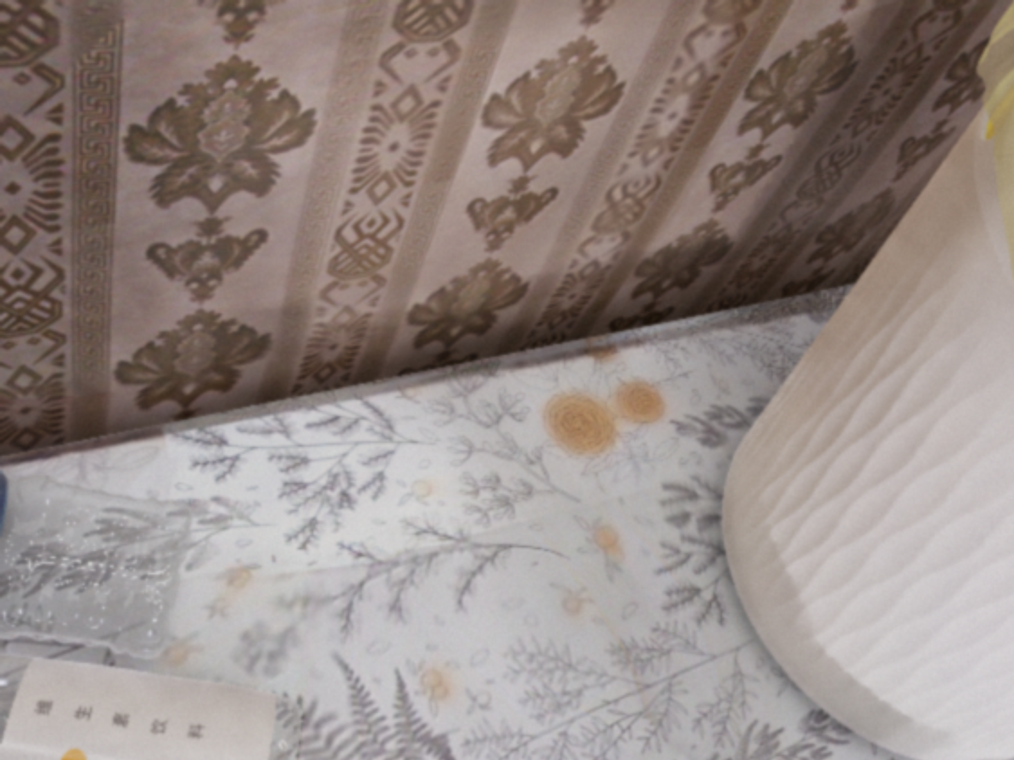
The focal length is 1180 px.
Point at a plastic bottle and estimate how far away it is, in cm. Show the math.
Location: (94, 575)
Edges: (76, 640), (97, 490)
Apparent span = √((97 − 76)² + (640 − 490)²) = 151 px
Actual span ≈ 5.6 cm
Distance from the camera = focal length × actual span ÷ apparent span = 1180 × 5.6 ÷ 151 = 43.8 cm
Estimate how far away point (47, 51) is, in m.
0.36
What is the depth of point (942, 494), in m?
0.45
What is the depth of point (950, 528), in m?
0.45
